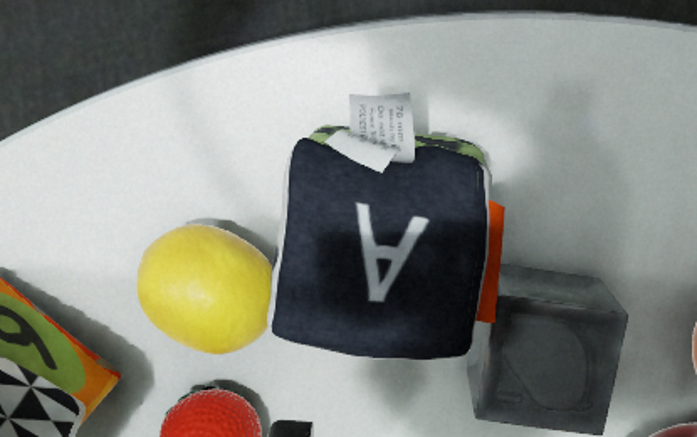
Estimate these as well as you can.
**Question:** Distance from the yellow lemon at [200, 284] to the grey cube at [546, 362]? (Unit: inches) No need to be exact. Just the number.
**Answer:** 6

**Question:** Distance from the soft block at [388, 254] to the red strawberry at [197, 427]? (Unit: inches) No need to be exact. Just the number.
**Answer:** 5

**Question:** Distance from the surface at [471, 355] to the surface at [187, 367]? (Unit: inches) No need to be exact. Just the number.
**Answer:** 5

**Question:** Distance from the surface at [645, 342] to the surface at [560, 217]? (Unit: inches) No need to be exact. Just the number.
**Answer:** 3

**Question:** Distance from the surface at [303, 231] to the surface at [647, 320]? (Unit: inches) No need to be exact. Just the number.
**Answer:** 7

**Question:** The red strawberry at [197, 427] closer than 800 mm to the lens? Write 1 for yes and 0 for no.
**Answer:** 1

